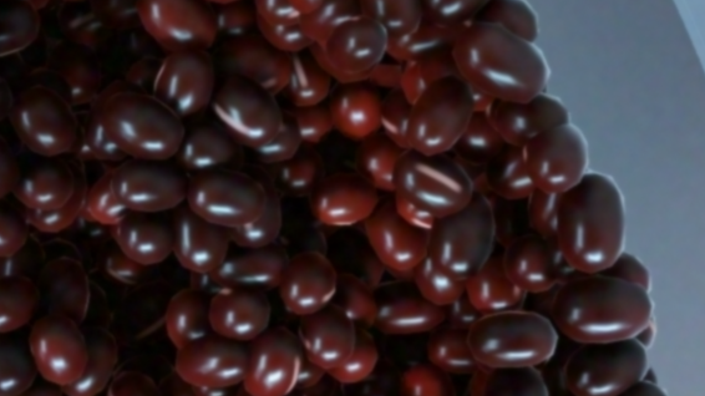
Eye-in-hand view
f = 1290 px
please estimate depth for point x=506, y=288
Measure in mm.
126mm
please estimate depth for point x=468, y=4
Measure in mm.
109mm
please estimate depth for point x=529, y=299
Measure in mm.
130mm
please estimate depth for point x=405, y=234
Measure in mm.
124mm
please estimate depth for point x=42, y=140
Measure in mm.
114mm
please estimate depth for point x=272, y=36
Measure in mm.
116mm
